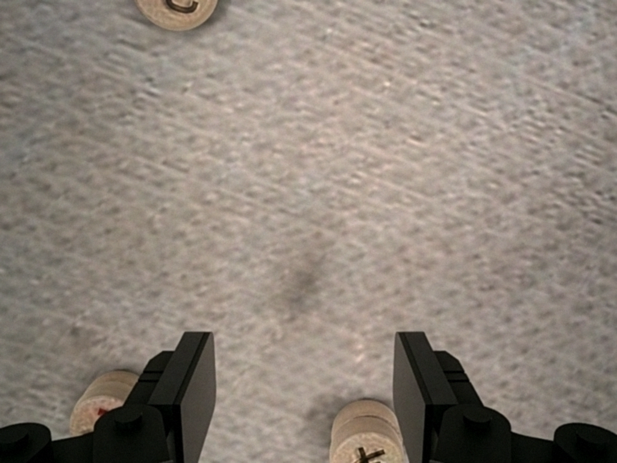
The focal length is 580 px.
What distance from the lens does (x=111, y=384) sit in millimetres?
197

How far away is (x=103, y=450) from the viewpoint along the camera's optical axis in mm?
98

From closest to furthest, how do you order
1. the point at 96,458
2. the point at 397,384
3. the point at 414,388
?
the point at 96,458
the point at 414,388
the point at 397,384

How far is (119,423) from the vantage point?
0.104m

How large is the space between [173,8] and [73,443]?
121 millimetres

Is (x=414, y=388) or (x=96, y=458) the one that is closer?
(x=96, y=458)

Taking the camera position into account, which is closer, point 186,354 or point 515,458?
point 515,458

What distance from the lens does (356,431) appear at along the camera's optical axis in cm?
19.5

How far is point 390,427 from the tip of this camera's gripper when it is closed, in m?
0.068

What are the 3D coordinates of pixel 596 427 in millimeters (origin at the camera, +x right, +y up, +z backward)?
(52, -35, -105)

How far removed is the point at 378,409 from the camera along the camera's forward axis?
0.207m

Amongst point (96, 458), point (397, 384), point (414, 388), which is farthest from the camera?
point (397, 384)

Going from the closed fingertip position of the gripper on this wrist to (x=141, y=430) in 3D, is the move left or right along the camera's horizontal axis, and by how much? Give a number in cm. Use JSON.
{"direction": "left", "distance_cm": 2.9}

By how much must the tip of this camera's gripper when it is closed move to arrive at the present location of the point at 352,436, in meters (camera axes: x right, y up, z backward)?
(0.016, -0.032, -0.046)

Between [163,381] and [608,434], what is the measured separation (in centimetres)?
8.5

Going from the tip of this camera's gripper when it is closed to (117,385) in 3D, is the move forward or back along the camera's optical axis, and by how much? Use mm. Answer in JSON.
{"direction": "forward", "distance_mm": 48}

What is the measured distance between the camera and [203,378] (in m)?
0.137

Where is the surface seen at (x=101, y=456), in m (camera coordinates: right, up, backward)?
(-0.034, -0.037, -0.097)

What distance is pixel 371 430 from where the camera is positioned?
195 mm

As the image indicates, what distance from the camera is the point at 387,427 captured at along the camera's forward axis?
199 mm

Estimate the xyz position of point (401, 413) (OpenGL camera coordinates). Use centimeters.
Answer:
(2.2, -4.4, -14.1)

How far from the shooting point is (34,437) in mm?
102

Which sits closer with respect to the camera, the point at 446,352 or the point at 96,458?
the point at 96,458

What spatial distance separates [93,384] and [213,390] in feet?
0.244

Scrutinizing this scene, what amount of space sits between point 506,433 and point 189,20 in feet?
0.450
